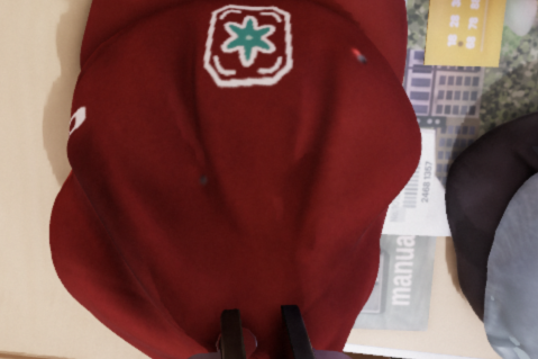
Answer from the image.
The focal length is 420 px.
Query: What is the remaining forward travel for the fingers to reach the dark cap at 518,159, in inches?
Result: Roughly 4.5 in ahead of the tips.
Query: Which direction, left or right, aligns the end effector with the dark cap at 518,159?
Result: Should be right.
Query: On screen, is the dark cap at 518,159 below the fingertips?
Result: No.
